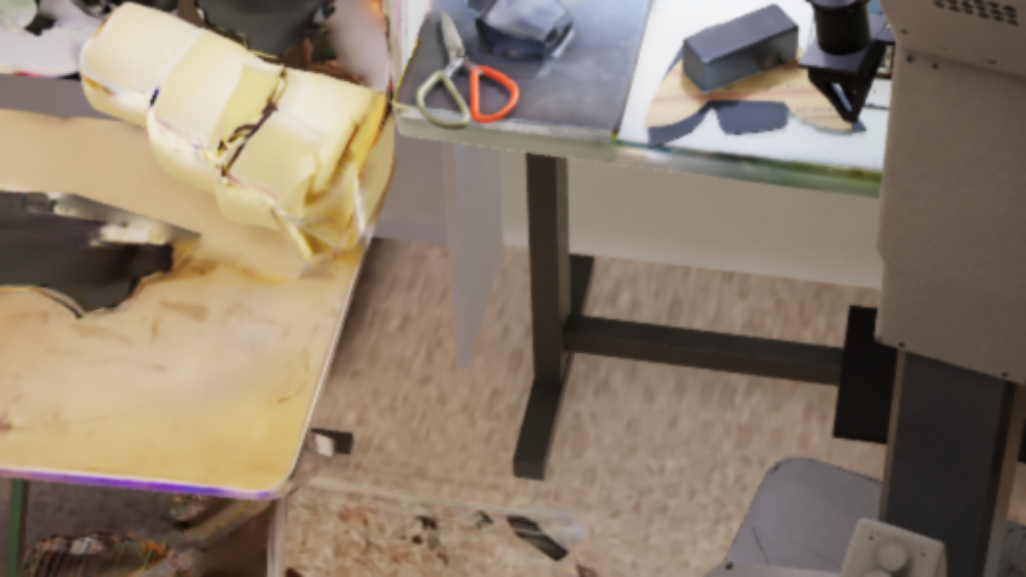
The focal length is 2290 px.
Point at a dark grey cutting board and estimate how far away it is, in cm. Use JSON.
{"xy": [589, 88], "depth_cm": 267.1}
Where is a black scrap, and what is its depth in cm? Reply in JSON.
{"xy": [119, 254], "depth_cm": 283.9}
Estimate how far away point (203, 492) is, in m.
2.557
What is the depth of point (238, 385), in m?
2.665
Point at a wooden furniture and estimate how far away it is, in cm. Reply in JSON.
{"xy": [240, 413], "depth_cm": 263.1}
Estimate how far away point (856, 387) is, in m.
3.119
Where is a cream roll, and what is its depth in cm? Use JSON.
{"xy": [232, 121], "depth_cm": 274.8}
